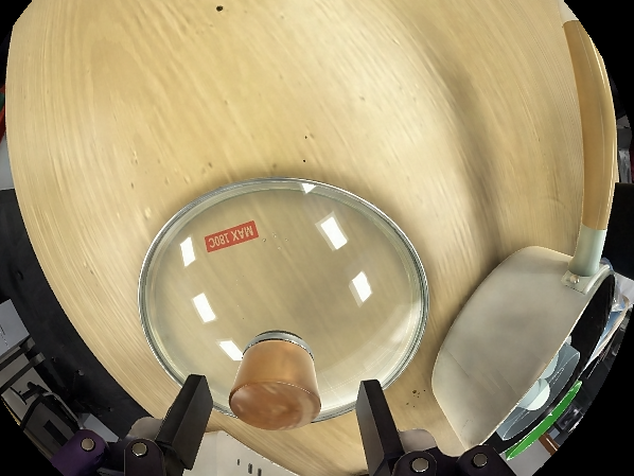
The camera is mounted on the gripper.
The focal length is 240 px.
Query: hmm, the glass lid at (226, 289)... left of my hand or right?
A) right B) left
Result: B) left
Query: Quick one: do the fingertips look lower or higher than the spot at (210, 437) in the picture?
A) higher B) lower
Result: A) higher
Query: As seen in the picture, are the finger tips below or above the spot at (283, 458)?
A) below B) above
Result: B) above
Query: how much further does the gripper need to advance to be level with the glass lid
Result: 20 millimetres
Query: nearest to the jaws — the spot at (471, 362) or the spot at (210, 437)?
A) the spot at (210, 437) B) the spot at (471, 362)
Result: B) the spot at (471, 362)
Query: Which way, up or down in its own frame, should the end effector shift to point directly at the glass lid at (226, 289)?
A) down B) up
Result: B) up
